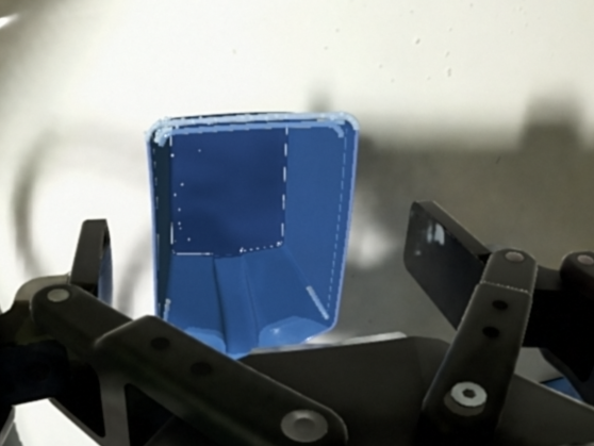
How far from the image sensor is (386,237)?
0.773ft

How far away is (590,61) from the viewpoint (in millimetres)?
229

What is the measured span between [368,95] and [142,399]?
149 mm

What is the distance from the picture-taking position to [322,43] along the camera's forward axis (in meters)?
0.196

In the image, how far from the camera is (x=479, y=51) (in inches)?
8.37

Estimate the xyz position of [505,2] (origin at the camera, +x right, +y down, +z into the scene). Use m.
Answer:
(0.086, -0.083, 0.207)

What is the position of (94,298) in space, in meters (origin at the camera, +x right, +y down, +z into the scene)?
(-0.038, 0.015, 0.104)

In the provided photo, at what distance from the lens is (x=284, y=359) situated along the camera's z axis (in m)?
0.097

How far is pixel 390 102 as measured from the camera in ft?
0.694

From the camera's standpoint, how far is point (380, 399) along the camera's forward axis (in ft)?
0.288

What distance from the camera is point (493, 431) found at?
7.7cm

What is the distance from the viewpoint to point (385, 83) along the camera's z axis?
0.208 metres

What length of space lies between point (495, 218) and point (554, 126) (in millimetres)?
48

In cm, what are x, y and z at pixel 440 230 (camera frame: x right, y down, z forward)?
(3.8, 0.2, 15.0)

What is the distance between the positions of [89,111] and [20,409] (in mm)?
143
